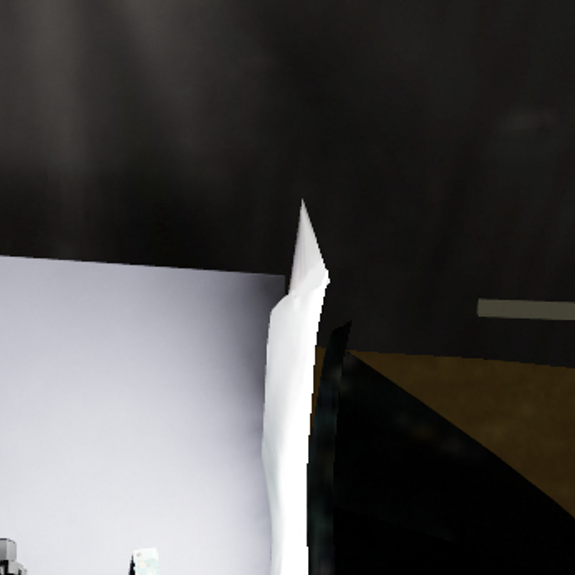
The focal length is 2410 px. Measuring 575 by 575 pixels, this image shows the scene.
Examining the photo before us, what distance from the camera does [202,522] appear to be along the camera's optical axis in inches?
132.49

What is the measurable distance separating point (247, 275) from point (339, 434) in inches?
20.82

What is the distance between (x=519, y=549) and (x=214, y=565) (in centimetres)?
49.1

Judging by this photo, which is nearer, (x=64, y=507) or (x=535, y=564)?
(x=535, y=564)

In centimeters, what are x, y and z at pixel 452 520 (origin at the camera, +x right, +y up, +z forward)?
(21.2, -29.9, 309.4)

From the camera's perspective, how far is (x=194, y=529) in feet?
11.025

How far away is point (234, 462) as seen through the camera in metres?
3.406

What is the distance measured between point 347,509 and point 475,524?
235mm

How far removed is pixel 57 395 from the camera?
343.3cm

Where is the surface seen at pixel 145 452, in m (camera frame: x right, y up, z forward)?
(-0.200, -0.233, 3.405)

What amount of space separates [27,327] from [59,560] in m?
0.358

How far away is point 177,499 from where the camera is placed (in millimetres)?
3378

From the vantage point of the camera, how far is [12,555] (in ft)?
10.287

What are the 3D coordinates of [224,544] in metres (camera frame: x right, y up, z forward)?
(-0.088, -0.358, 3.354)

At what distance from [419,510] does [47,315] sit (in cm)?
68.0

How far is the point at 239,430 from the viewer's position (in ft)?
11.244

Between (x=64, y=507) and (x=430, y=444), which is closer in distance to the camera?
(x=430, y=444)

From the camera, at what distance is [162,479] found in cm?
338.9

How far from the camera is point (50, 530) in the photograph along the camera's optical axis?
334.6cm

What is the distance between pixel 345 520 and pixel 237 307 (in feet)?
1.389

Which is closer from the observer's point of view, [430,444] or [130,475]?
[430,444]
